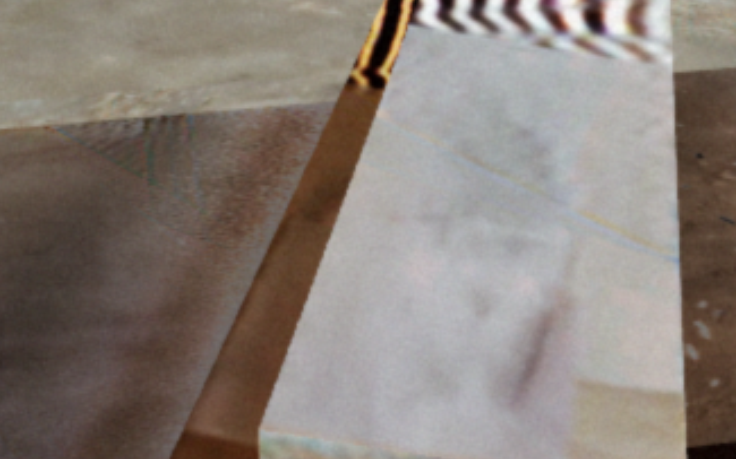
Of the surface at <528, 10> and the surface at <329, 412>, the one in front from the camera's view is the surface at <329, 412>.
Of the surface at <728, 245> and the surface at <610, 211>, the one in front from the camera's view is the surface at <610, 211>.
Of the surface at <429, 134> and the surface at <460, 437>, the one in front from the camera's view is the surface at <460, 437>.
The direct distance between the surface at <329, 412> and the surface at <610, 211> works out to 14.5 cm.
The surface at <44, 170> has a depth from the camera of 65.1 cm.
Between the surface at <44, 170> and the surface at <528, 10>, the distance is 25.4 cm.
